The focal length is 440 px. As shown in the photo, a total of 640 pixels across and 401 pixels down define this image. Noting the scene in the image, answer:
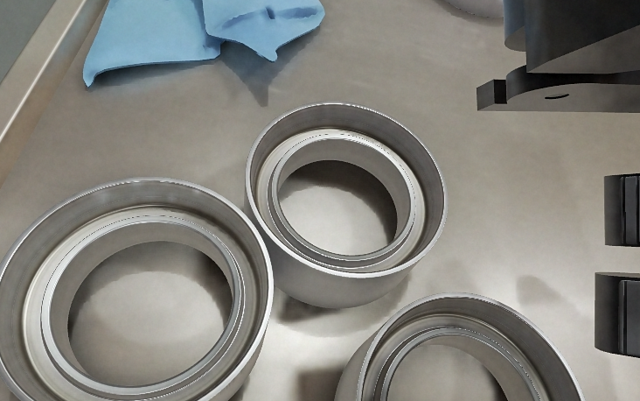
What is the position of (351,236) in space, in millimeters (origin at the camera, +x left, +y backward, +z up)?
(-13, -175, -15)

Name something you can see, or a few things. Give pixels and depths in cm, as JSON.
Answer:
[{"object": "silver metal ring", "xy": [500, 342], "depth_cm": 14.1}, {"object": "blue cloth", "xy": [148, 16], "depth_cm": 21.2}]

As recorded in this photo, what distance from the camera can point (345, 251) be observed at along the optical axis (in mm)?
171

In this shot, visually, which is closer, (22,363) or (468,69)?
(22,363)

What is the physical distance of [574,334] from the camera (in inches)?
6.66

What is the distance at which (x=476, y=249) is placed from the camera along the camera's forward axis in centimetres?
18.2

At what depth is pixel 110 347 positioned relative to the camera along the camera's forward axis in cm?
14.1

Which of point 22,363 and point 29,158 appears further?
point 29,158

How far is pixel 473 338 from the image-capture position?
0.14 meters

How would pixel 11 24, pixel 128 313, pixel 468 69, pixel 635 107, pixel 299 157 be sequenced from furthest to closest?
pixel 11 24
pixel 468 69
pixel 299 157
pixel 128 313
pixel 635 107

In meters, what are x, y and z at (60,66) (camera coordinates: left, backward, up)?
(0.104, -0.187, 0.054)

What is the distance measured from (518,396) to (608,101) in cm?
11.0

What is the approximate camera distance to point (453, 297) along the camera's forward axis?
0.13 m

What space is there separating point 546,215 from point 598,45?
17.5cm

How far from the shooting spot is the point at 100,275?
0.499 ft

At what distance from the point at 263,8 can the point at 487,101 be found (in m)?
0.17

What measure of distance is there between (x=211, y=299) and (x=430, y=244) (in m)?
0.08

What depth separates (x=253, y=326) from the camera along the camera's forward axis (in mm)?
131
